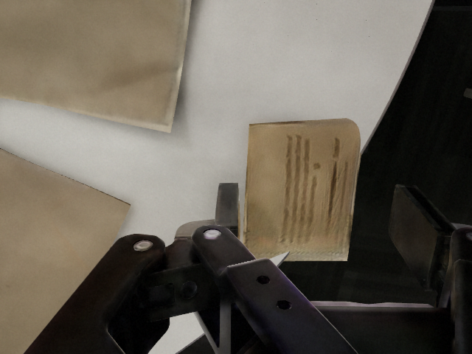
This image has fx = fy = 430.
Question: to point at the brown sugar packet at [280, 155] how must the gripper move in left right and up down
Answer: left 12 mm, then up 15 mm

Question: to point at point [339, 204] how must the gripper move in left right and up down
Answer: right 14 mm, then down 7 mm

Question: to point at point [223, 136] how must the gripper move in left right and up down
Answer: left 35 mm, then up 22 mm

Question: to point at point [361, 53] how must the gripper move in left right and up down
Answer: right 17 mm, then up 55 mm

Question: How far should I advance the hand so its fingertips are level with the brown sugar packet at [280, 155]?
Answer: 11 mm

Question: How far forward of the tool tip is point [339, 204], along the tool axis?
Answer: 13 mm

